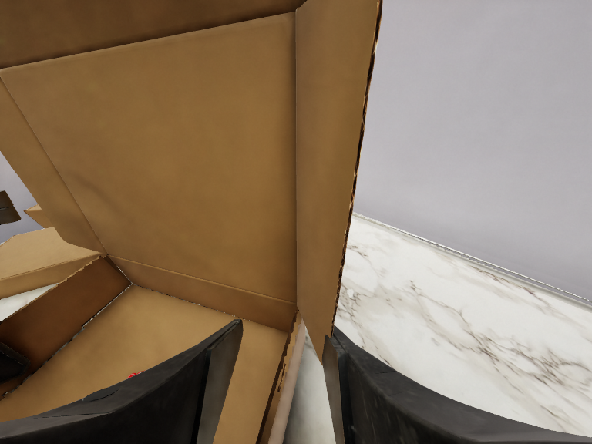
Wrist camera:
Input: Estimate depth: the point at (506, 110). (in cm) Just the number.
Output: 18.9
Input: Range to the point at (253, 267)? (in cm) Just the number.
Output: 15.4
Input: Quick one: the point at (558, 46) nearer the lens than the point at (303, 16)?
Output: nope
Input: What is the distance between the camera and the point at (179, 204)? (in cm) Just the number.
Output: 14.8
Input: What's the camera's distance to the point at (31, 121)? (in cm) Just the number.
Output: 15.6
